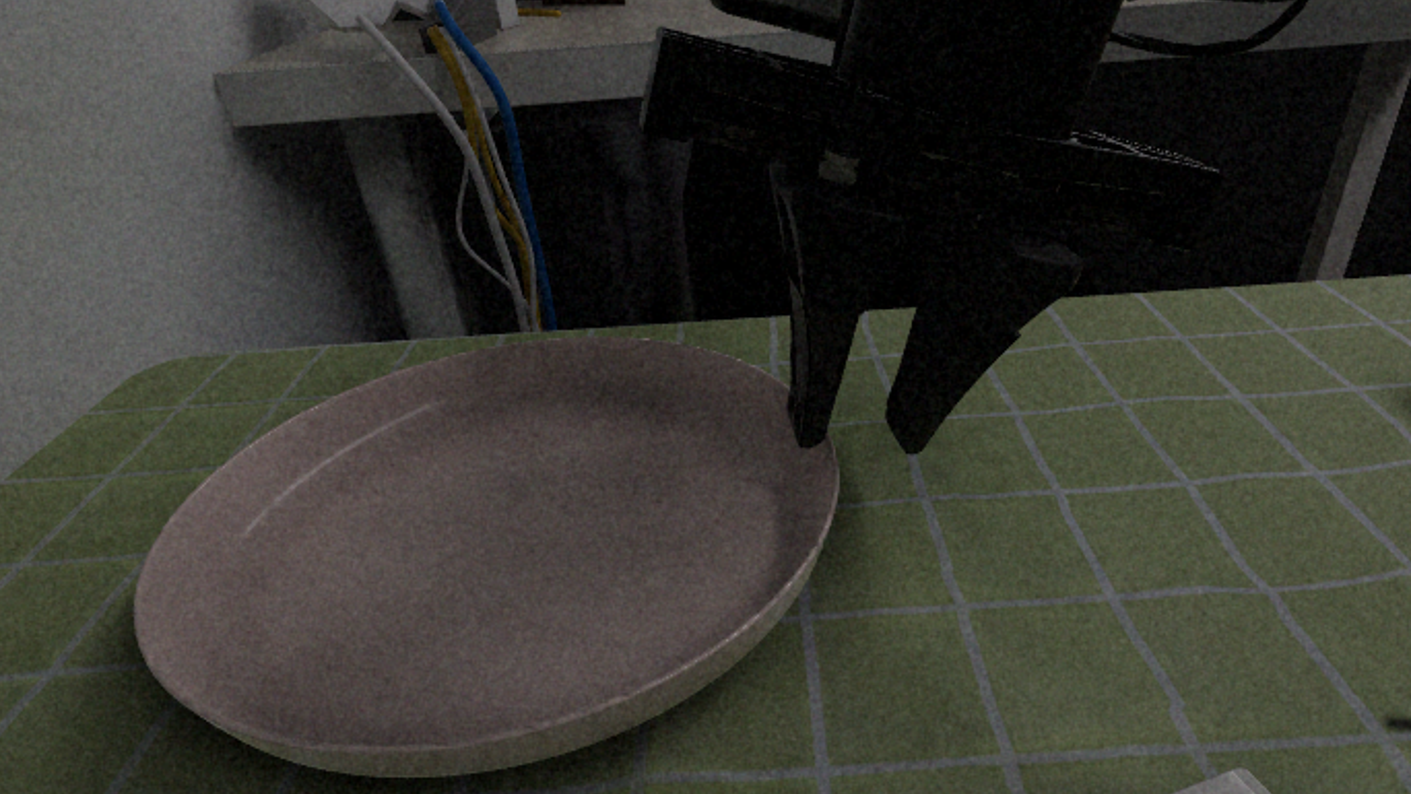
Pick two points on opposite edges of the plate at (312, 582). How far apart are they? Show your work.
Physical size ≈ 18.1 cm
Edge pixels: (138, 647), (839, 472)
Size in pixels = √((839 - 138)² + (647 - 472)²) = 723 px
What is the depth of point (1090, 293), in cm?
71.1
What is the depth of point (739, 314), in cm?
68.7
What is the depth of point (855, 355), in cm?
34.4
